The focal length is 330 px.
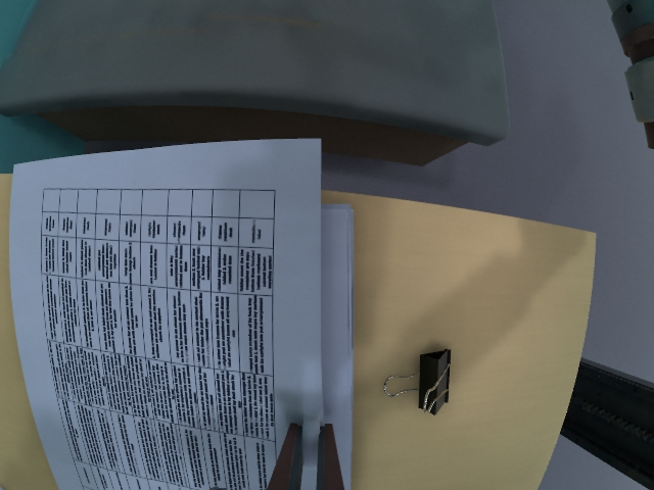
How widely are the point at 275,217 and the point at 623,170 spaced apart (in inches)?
73.09

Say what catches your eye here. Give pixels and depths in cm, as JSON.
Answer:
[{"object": "black binder clip", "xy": [435, 394], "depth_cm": 19.0}, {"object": "paper sheet", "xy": [348, 386], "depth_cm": 18.7}]

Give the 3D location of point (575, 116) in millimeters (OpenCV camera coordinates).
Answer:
(1114, -574, 1097)

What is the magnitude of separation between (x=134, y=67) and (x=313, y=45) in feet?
1.030

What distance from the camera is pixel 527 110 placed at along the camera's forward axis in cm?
105.2

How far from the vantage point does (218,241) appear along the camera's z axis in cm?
16.6

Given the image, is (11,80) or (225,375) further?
(11,80)

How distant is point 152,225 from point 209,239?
0.036 meters

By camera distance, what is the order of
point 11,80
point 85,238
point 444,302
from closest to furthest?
1. point 85,238
2. point 444,302
3. point 11,80

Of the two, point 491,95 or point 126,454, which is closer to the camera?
point 126,454

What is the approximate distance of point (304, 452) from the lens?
145 mm

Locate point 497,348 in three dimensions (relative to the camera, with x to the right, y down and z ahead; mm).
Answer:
(128, 78, 215)

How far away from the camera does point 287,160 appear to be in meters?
0.166

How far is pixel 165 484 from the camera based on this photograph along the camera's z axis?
0.165 metres

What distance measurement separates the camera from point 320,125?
71.6 centimetres

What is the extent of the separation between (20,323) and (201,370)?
142 millimetres

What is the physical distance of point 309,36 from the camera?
0.484 metres

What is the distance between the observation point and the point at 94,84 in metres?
0.431
